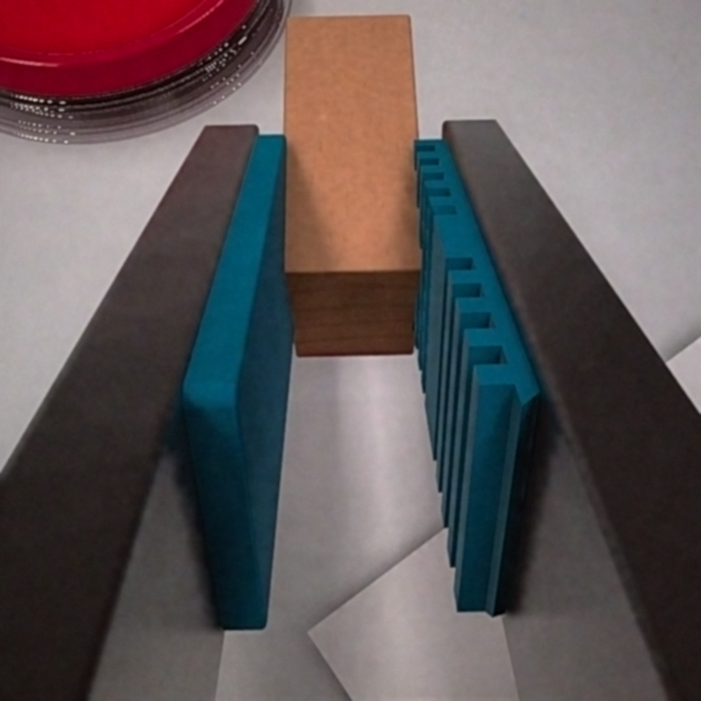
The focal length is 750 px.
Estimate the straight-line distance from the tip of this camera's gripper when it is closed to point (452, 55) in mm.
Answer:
89

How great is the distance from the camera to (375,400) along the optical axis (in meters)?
0.13

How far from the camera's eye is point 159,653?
0.04 meters

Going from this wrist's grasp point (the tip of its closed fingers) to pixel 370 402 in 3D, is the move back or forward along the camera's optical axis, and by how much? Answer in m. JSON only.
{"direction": "forward", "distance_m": 0.041}

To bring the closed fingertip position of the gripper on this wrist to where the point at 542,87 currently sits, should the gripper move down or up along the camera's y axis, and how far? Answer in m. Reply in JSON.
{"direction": "up", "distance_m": 0.040}

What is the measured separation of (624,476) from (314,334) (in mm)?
56

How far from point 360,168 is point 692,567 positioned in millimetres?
58

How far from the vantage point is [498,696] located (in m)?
0.11

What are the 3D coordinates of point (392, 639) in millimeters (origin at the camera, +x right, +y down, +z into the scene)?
(6, 42, 107)

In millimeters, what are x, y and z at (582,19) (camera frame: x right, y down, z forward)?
(50, -72, 161)

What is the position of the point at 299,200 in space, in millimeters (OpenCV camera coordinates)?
(-5, -16, 77)

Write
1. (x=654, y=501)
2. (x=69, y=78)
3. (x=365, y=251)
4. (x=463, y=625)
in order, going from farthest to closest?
(x=69, y=78), (x=463, y=625), (x=365, y=251), (x=654, y=501)

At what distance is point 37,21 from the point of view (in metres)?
0.14

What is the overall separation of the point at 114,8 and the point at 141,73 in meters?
0.01

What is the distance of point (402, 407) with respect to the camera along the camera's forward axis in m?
0.13

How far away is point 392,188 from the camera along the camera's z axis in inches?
3.06

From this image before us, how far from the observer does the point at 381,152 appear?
8.0 cm

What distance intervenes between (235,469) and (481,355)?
0.02m

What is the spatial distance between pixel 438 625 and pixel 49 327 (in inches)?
3.27

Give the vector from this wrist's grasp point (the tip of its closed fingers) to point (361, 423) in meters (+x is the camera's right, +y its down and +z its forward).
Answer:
(0.002, 0.027, 0.040)

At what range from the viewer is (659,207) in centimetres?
14.2

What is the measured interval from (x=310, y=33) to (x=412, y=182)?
0.02 m

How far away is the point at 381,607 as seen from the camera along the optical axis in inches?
4.27

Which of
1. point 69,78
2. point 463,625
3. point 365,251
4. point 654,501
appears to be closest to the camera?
point 654,501

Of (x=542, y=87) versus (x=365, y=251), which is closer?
(x=365, y=251)

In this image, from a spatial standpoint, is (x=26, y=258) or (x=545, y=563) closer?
(x=545, y=563)

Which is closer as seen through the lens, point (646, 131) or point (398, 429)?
point (398, 429)
